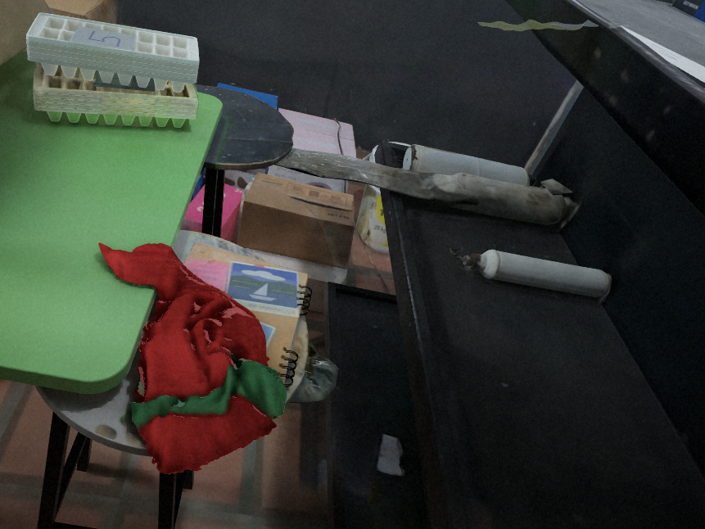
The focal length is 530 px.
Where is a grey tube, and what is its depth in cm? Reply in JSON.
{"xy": [499, 269], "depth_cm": 83.0}
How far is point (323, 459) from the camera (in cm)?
121.8
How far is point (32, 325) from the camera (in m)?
0.52
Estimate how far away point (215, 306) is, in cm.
58.5
